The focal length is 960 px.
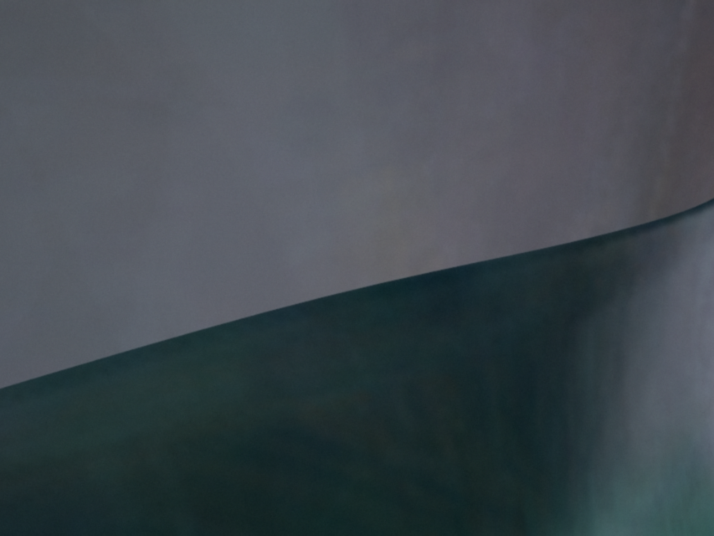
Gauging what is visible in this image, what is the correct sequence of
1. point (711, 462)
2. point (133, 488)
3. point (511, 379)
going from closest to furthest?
1. point (133, 488)
2. point (511, 379)
3. point (711, 462)

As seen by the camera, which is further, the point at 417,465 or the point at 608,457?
the point at 608,457

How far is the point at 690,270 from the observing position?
0.343 feet

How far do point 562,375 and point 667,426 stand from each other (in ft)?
0.105

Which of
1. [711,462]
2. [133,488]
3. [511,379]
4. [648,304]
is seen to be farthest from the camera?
[711,462]

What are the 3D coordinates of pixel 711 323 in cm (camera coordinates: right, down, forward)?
(4.4, 0.7, 11.8)

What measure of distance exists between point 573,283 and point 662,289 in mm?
22

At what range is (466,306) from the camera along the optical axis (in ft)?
0.219

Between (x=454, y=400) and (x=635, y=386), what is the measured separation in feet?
0.105

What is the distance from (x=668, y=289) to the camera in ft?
0.320

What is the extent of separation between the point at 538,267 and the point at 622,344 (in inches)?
0.75

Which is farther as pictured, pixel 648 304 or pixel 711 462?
pixel 711 462

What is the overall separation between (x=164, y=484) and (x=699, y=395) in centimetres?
8.3

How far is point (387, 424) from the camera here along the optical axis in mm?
63

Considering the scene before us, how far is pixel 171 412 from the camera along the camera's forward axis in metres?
0.051

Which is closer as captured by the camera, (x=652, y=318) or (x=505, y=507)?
(x=505, y=507)

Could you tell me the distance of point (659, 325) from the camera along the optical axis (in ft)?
0.316

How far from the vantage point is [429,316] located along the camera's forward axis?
6.4 cm

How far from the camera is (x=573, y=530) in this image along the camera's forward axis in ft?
0.267

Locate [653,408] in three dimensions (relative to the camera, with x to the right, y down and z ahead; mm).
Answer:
(30, 14, 98)

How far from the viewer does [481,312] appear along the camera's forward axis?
6.8 cm

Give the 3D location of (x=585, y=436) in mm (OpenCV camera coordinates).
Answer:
(20, 14, 82)
